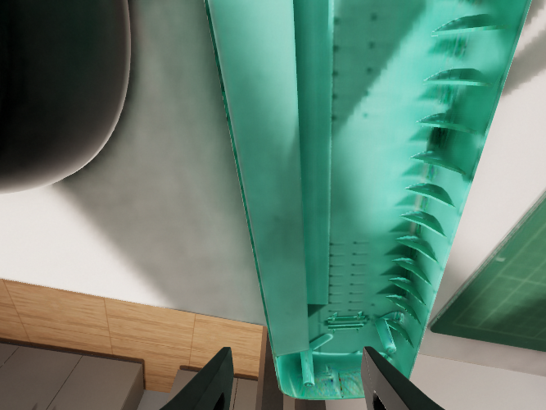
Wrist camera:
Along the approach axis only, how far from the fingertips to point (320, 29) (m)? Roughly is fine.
0.05m

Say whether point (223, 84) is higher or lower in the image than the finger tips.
higher

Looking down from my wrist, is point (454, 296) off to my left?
nope

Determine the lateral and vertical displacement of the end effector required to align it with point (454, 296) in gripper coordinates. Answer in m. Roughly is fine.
right 0.11m, then down 0.03m

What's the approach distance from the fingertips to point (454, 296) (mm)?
82mm

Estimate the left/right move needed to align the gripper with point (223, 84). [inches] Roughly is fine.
left 1in

